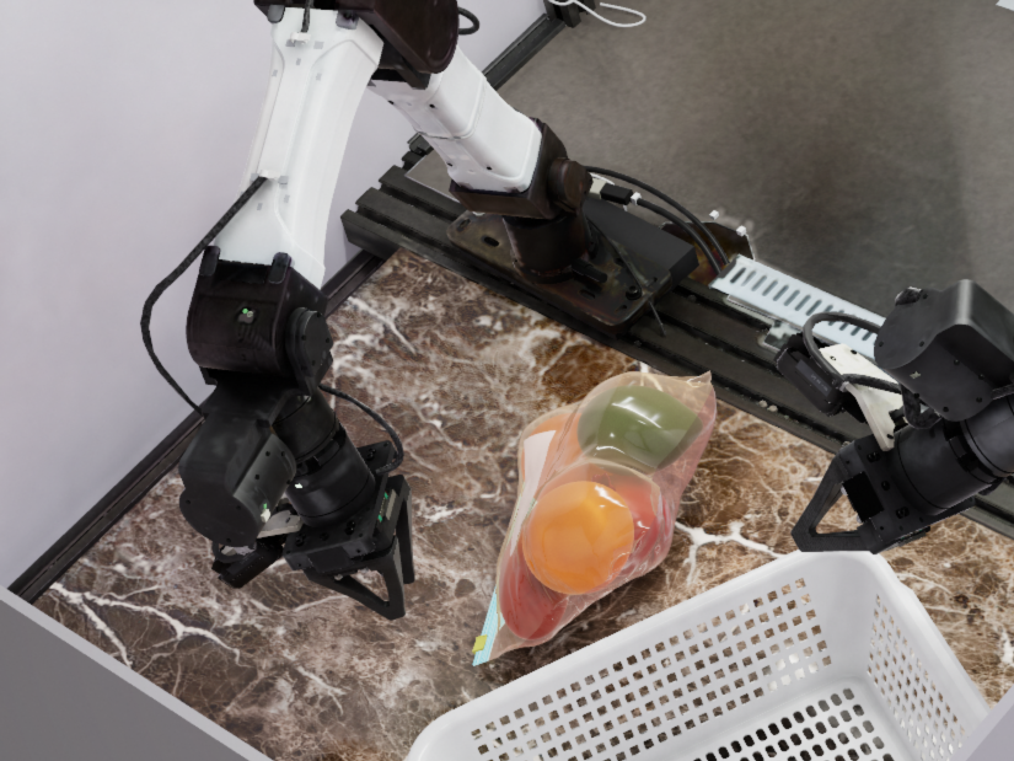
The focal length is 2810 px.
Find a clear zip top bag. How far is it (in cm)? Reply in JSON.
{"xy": [671, 428], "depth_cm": 198.9}
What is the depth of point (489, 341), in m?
2.238
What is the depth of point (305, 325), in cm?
178.9
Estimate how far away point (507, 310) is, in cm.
225.7
